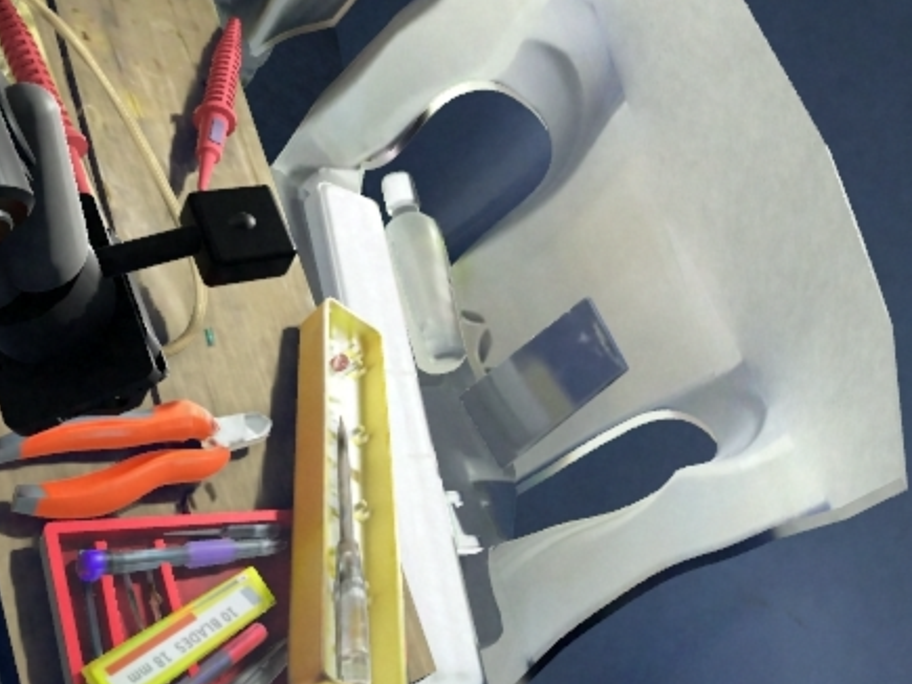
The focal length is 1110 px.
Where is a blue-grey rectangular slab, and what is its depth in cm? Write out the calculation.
Pixel: (556, 368)
Edge pixels: (480, 433), (609, 331)
Size in pixels = sqrt((609 - 480)^2 + (433 - 331)^2) = 164 px
Physical size: about 14.1 cm
Distance from the camera = focal length * physical size / size in pixels = 1110 * 14.1 / 164 = 95.4 cm
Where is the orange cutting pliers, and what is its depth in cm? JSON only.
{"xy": [61, 496], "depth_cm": 57.5}
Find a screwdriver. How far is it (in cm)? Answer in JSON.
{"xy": [349, 605], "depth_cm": 63.7}
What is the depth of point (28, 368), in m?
0.489
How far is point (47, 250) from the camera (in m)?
0.441
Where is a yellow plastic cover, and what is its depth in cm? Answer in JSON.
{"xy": [372, 445], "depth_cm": 74.8}
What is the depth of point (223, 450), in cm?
65.9
